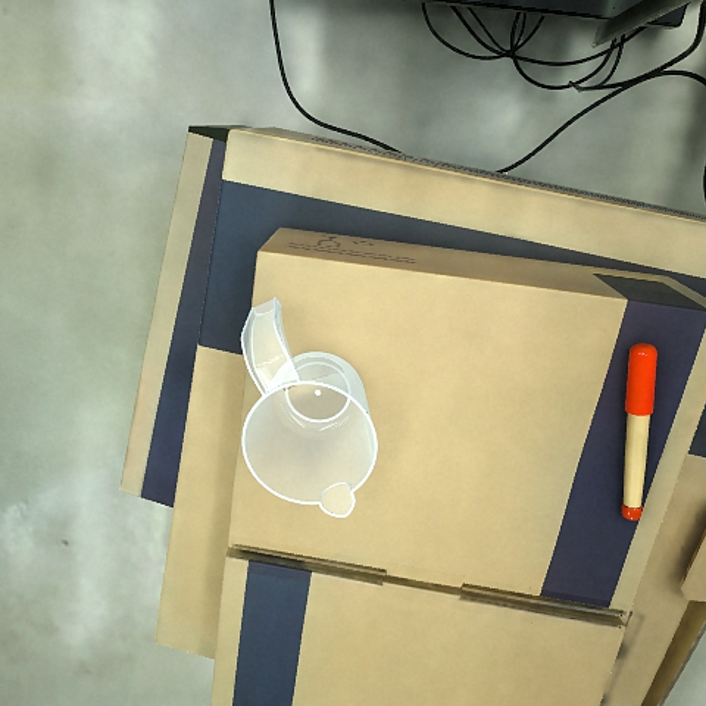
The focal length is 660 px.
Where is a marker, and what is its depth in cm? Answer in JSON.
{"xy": [637, 481], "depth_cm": 45.8}
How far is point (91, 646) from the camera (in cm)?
156.5
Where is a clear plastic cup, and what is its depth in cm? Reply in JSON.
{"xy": [300, 461], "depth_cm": 45.5}
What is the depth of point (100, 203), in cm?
119.3
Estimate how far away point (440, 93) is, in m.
1.05
